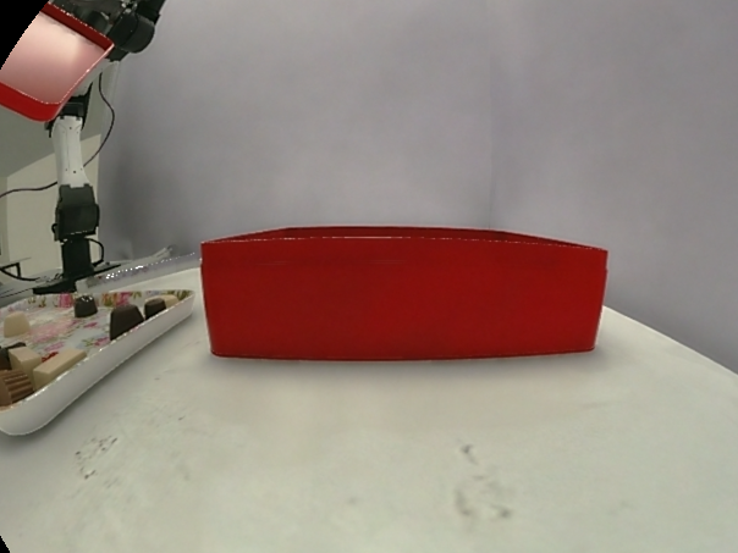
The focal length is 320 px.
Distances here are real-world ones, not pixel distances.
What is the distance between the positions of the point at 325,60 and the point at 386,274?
0.701 m

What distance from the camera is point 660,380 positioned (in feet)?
0.392

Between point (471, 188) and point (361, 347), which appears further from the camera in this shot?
point (471, 188)

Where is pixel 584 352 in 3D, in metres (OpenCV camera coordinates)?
(0.133, 0.045, 0.164)

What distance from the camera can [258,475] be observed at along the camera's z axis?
0.085 metres

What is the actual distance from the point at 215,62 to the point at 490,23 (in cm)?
67.4

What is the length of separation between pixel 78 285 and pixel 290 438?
0.389 meters

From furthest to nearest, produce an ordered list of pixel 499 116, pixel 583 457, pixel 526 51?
1. pixel 499 116
2. pixel 526 51
3. pixel 583 457

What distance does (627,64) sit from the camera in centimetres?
21.0

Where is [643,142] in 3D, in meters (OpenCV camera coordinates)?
(0.257, -0.139, 0.213)

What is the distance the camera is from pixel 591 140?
300 millimetres

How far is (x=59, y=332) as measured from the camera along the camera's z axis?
0.183 metres

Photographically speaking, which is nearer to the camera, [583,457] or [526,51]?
[583,457]

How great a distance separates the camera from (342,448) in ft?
0.329

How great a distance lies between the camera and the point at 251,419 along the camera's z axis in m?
0.116

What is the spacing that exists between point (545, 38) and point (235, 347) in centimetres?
57.9

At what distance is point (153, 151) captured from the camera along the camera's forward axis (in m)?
0.678
